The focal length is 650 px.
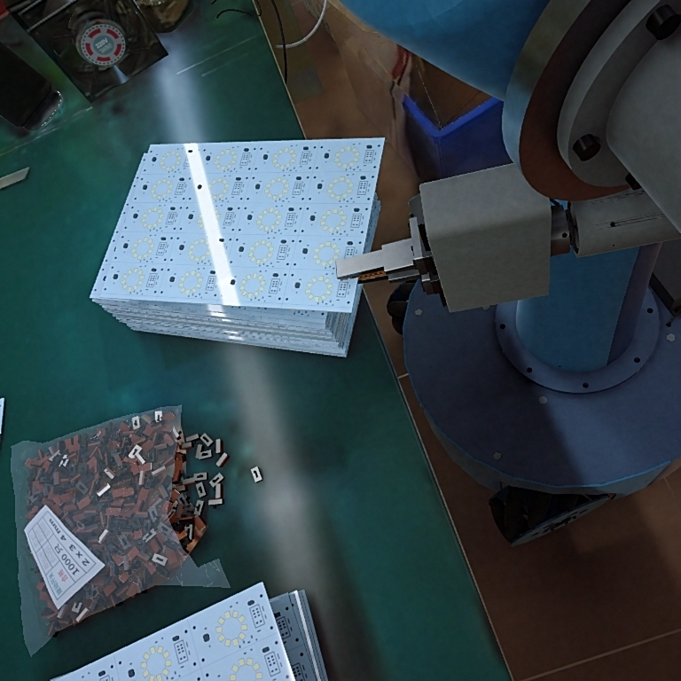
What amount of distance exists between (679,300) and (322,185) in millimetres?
696

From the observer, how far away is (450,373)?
3.538ft

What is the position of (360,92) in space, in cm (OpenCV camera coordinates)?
(4.8, -60.1, 157.9)

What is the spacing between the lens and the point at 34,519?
1.987 ft

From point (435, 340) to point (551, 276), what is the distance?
339 millimetres

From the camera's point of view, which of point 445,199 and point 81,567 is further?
point 81,567

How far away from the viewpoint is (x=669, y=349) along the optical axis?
1.01m

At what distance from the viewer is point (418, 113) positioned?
1.26 m

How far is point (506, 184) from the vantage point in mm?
439

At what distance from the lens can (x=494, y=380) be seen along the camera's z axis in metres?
1.06

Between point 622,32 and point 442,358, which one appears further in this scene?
point 442,358

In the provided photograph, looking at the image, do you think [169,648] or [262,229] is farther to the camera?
[262,229]

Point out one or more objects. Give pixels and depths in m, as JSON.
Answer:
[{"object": "panel", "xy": [219, 239], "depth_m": 0.573}]

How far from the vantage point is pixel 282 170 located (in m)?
0.58

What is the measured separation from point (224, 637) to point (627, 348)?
0.80 m

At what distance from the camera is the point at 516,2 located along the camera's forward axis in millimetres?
257

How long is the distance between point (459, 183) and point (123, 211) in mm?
362

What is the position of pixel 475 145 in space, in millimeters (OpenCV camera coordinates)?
(275, -396, 1322)
